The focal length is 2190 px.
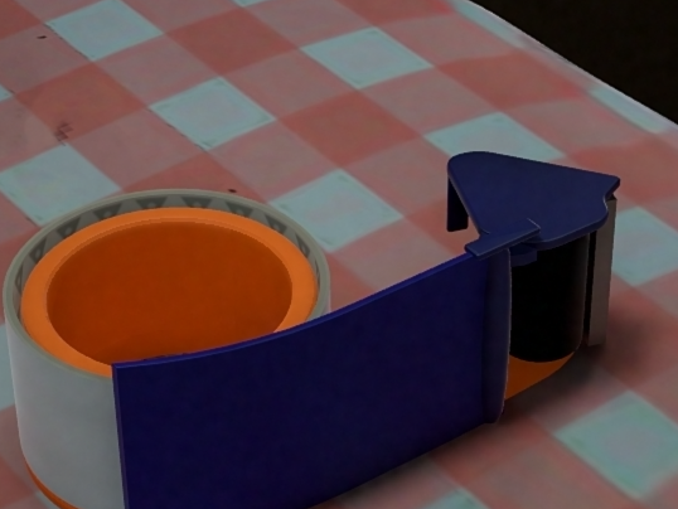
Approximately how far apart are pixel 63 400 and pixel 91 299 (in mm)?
53

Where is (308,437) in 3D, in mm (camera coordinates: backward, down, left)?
(-526, 44, 7)

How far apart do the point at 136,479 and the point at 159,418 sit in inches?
0.75

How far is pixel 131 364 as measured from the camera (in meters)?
0.50

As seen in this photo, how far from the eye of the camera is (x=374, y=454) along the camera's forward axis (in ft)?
1.78

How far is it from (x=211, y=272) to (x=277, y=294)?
2.3 centimetres

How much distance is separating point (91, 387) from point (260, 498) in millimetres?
52

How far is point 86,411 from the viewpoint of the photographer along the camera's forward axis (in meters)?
0.52

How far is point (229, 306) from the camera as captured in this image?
57.6cm

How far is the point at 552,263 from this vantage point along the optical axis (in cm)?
56.1

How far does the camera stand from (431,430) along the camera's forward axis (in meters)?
0.55

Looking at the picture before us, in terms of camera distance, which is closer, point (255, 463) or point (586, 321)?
point (255, 463)

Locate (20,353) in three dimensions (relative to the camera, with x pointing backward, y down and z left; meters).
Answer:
(-0.524, 0.024, 0.076)

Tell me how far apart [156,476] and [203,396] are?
0.03m

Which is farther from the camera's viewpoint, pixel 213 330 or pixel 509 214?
pixel 213 330

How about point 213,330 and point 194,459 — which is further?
point 213,330

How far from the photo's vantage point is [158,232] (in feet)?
1.85

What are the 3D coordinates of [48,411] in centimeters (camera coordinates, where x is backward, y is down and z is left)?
(-52.5, 3.8, 7.0)

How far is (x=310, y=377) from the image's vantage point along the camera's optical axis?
1.690ft

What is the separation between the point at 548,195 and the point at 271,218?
0.233ft

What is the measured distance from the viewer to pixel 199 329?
58.4 cm
